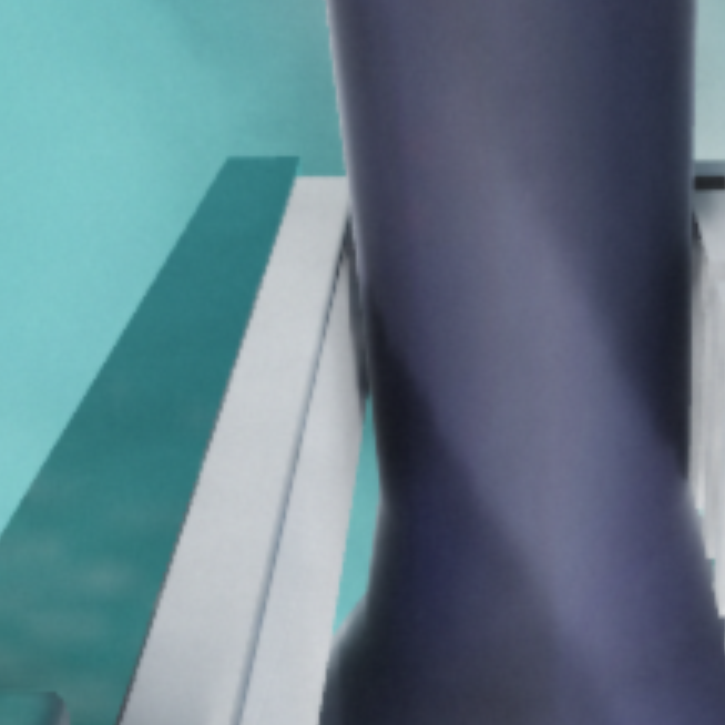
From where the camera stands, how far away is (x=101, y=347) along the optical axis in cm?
10.7

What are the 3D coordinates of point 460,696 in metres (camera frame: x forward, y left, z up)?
(0.069, -0.004, -0.015)

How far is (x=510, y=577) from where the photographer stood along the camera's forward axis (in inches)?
2.65

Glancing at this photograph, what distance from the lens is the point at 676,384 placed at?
0.220 ft

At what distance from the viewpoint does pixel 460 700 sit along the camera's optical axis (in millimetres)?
69

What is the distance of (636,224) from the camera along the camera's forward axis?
6.2cm

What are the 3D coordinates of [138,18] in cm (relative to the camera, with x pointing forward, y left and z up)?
(9.6, 1.3, 2.1)

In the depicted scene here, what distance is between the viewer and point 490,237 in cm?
6.1

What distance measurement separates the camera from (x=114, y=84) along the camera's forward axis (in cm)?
9.8

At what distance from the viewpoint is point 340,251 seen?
67 mm

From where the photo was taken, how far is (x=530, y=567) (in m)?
0.067

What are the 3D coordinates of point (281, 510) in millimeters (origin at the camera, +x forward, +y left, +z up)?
(49, 3, -5)
